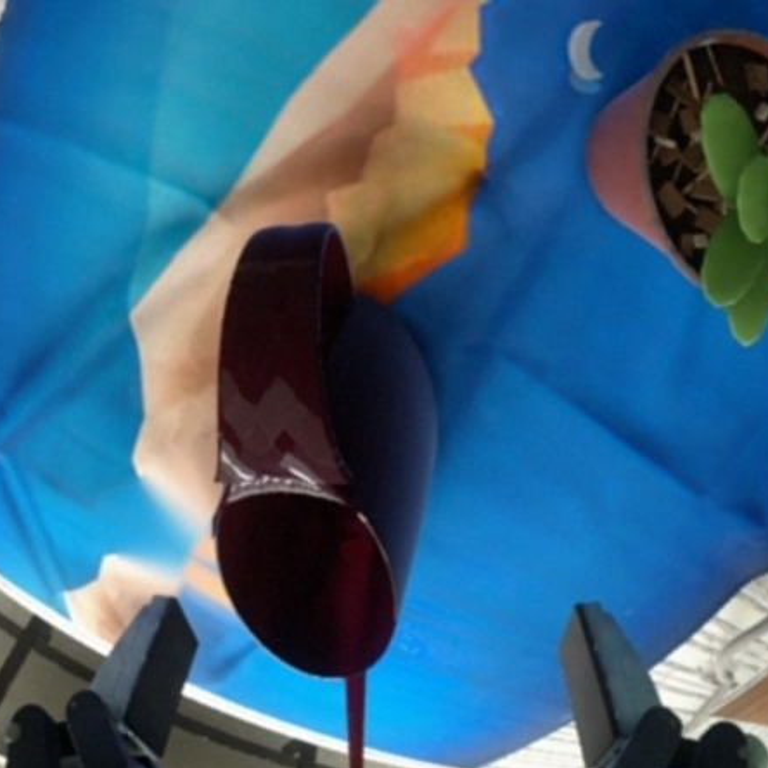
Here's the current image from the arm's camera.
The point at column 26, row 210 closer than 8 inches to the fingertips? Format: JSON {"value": false}
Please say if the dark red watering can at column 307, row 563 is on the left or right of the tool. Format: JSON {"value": "left"}
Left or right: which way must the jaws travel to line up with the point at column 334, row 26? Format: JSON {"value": "left"}
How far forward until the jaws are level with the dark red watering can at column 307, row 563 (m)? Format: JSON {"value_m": 0.117}
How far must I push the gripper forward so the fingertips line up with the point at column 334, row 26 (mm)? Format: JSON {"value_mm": 174}
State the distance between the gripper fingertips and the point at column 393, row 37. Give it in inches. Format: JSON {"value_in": 9.6}
